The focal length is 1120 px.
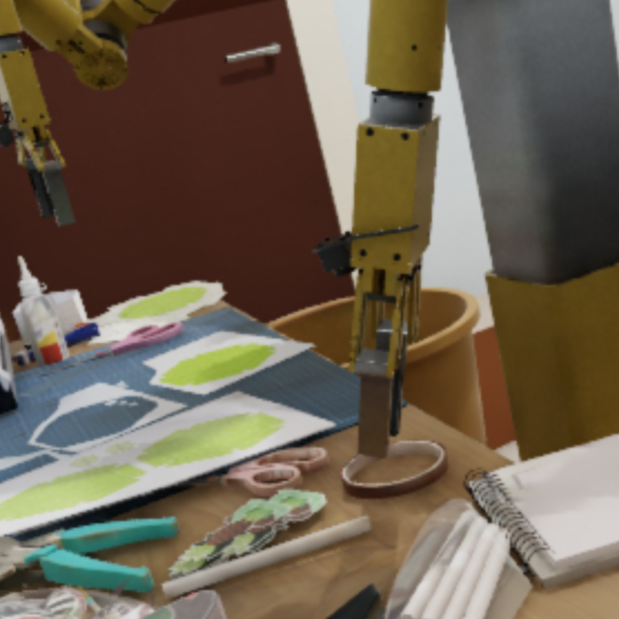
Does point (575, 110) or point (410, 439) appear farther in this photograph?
point (575, 110)

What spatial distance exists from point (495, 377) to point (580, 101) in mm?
1528

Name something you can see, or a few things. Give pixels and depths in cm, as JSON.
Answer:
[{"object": "brown tape ring", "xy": [397, 448], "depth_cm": 92.3}, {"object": "spiral notebook", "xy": [548, 499], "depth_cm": 74.2}]

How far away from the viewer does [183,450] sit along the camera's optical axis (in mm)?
1029

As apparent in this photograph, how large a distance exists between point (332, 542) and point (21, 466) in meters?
0.452

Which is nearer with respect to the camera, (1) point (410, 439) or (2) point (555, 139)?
(1) point (410, 439)

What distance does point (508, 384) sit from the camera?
1417mm

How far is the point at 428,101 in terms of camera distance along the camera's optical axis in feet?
2.440

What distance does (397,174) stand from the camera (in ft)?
2.395

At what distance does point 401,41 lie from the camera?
721 millimetres

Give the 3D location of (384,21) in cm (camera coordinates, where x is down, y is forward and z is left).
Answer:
(-17.8, 72.3, -4.8)

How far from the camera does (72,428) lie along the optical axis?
121.3 centimetres

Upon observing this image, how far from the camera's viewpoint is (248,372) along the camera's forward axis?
1.247 meters

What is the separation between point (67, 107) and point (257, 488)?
1.770 metres

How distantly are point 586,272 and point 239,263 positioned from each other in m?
1.508

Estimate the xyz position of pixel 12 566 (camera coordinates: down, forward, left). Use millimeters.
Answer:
(189, 832, 216)

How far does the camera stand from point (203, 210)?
8.737ft
